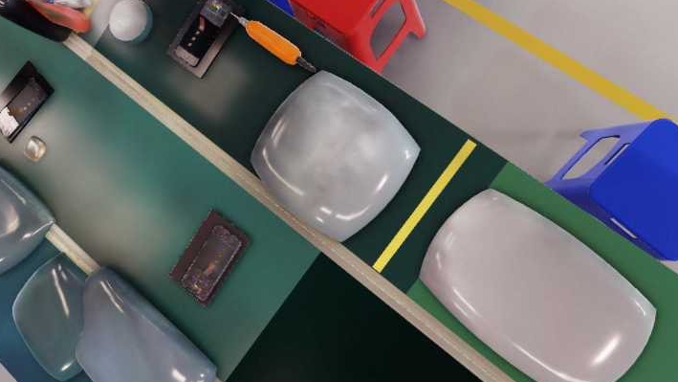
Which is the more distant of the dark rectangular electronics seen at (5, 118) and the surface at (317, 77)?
The dark rectangular electronics seen at (5, 118), I'd say.
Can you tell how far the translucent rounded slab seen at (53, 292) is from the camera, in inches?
Its depth is about 41.4 inches.
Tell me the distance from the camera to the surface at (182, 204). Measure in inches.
40.9 inches or so.
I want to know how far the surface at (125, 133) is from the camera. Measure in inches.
Roughly 42.6 inches.
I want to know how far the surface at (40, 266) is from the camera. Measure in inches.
Somewhere near 44.0 inches.
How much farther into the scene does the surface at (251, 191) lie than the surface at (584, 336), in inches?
My estimate is 7.9 inches.
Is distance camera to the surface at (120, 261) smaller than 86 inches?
yes
